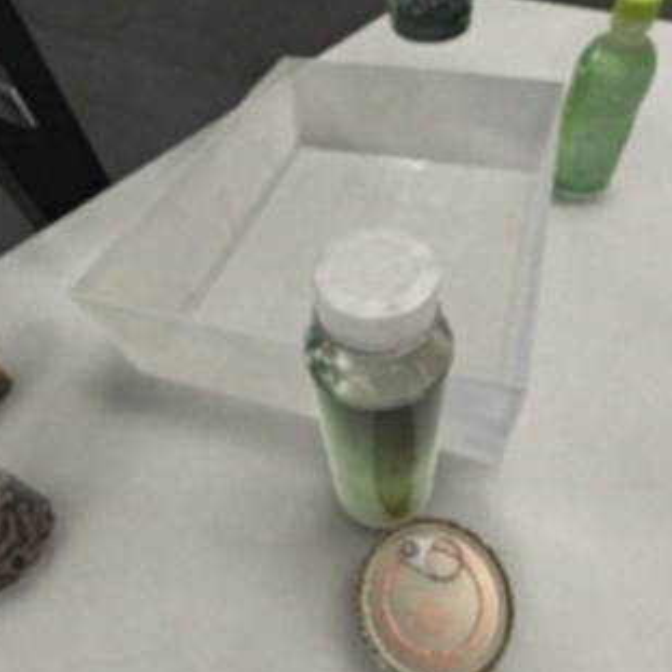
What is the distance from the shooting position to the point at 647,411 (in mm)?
293

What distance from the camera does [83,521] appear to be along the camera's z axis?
0.288 meters

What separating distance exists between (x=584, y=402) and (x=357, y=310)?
24.2cm

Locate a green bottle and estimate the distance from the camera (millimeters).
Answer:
(383, 446), 175 millimeters

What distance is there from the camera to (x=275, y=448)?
0.305m

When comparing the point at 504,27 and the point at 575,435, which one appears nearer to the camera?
the point at 575,435

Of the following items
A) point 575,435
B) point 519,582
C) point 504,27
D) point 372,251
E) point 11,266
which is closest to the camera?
point 372,251

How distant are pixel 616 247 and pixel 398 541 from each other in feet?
1.061

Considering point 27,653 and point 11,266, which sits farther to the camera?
point 11,266

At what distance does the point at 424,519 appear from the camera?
23.6 centimetres

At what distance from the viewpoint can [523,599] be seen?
0.234m

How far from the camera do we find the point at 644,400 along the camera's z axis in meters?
0.298

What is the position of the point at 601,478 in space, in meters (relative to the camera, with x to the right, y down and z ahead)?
(0.165, 0.088, 0.269)

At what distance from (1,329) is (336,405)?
363 millimetres

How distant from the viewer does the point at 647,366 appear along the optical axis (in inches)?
12.38

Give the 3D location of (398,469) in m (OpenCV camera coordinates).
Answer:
(0.028, 0.058, 0.195)

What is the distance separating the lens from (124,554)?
0.273 m

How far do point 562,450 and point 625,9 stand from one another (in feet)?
1.054
